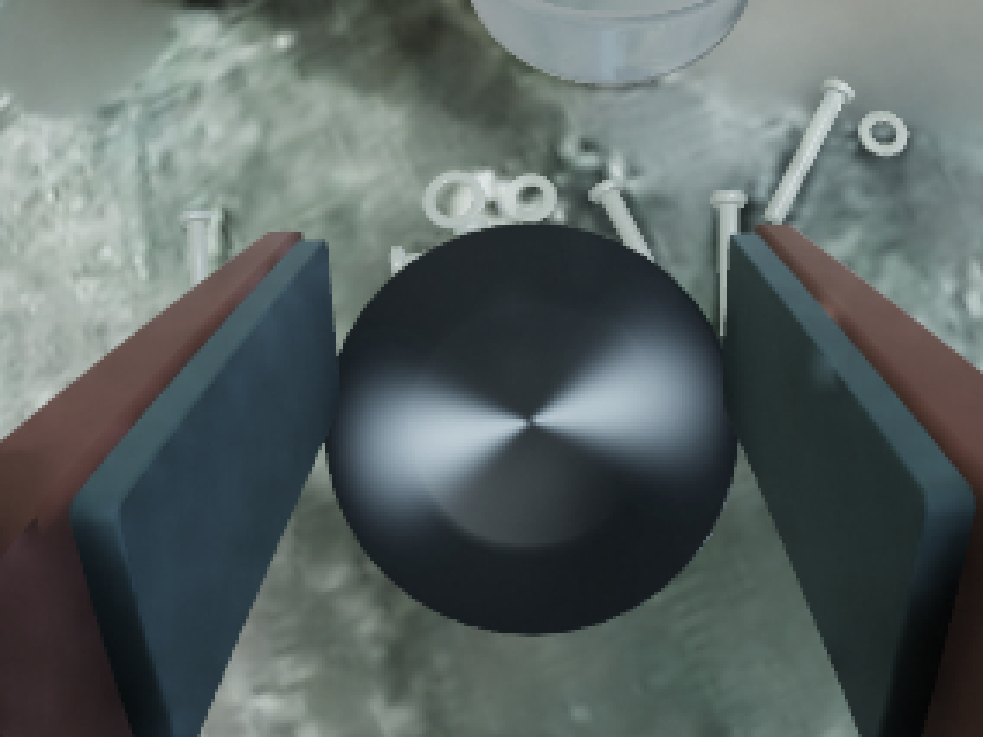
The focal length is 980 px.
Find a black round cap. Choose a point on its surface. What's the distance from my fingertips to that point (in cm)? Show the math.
Where the fingertips would meet: pixel (529, 316), depth ~ 10.8 cm
Black round cap: pixel (486, 413), depth ~ 10.6 cm
Forward = object depth - fingertip depth = 10.6 - 10.8 = -0.2 cm
Right of the fingertips ~ -0.5 cm
Down from the fingertips ~ 1.1 cm
Total distance = sqrt(forward**2 + right**2 + down**2) = sqrt((-0.2)**2 + (-0.5)**2 + 1.1**2) = 1.2 cm
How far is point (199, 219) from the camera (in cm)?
18.5
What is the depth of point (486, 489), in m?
0.10
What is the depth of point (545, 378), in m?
0.11
